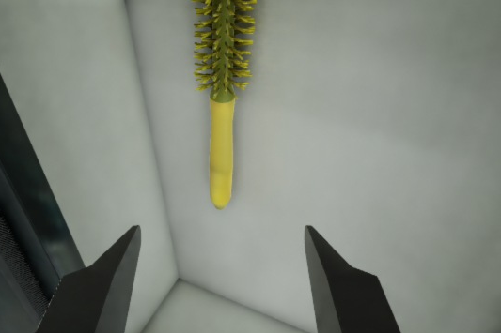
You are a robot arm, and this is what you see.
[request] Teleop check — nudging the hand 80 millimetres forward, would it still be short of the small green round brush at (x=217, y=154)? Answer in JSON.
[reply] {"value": true}
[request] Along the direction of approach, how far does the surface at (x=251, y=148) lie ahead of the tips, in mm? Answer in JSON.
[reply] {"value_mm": 204}
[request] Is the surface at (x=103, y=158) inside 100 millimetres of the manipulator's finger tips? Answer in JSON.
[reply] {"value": false}
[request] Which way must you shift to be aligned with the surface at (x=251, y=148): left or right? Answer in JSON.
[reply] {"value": "right"}
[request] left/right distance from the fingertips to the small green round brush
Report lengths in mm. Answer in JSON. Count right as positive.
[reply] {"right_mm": -7}
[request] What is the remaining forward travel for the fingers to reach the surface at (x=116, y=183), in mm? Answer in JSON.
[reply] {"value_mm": 208}
